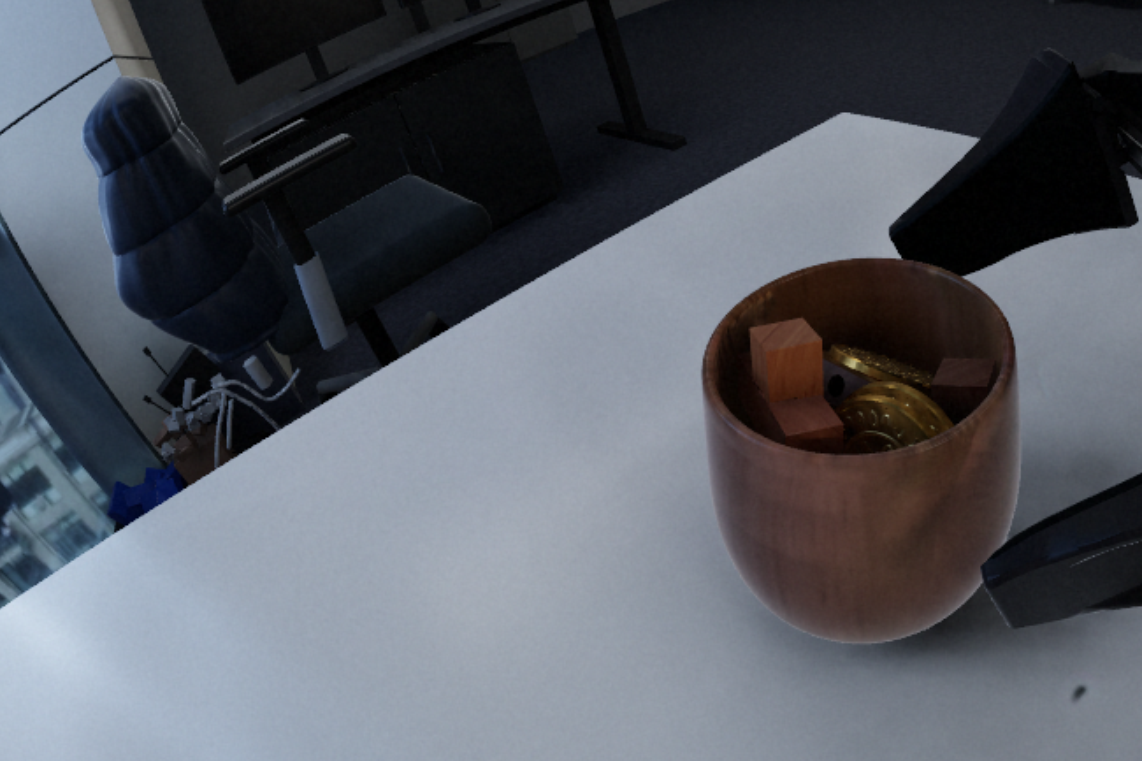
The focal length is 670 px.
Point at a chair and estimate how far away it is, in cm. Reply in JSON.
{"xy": [410, 222], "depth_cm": 129.1}
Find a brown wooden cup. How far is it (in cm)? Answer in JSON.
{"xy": [917, 554], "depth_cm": 11.3}
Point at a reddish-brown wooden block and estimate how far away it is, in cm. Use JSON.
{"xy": [789, 357], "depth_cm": 12.8}
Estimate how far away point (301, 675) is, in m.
0.18
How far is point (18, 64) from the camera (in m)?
1.09
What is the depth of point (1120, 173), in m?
0.15
